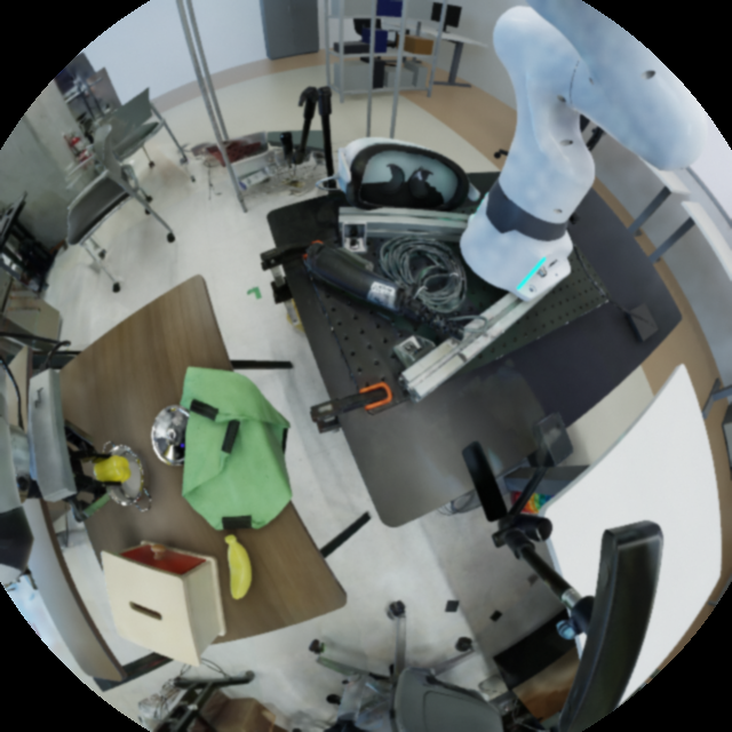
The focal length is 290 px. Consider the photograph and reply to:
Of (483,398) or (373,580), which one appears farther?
(373,580)

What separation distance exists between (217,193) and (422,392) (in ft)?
6.407

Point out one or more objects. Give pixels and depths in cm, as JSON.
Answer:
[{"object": "yellow bell pepper", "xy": [104, 468], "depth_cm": 29.0}, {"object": "silver pot lid", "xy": [174, 445], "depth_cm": 38.3}, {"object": "green cloth", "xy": [219, 429], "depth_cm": 39.1}, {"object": "black cylinder", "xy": [363, 276], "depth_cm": 39.6}, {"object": "headset", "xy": [360, 169], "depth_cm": 36.0}, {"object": "wooden box", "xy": [190, 619], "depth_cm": 21.8}]

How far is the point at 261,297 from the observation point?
1266 millimetres

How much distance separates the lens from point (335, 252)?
0.413 meters

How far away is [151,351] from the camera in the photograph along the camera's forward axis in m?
0.434

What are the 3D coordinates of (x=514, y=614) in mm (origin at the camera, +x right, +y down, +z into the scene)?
(649, 1091, 835)

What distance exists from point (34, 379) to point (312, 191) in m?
1.714

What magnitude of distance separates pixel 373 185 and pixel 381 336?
25.1 centimetres

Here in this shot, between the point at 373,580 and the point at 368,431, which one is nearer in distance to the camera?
the point at 368,431

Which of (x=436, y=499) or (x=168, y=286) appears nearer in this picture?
(x=436, y=499)

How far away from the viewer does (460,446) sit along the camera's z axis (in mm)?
386

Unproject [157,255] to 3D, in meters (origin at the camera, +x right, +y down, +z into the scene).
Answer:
(-1.250, -0.661, 1.355)

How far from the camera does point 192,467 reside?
14.61 inches

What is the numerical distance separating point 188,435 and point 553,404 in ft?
1.900

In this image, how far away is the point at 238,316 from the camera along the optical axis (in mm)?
1233

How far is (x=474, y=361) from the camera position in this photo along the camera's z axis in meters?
0.414

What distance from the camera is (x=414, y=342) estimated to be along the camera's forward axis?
0.412 m
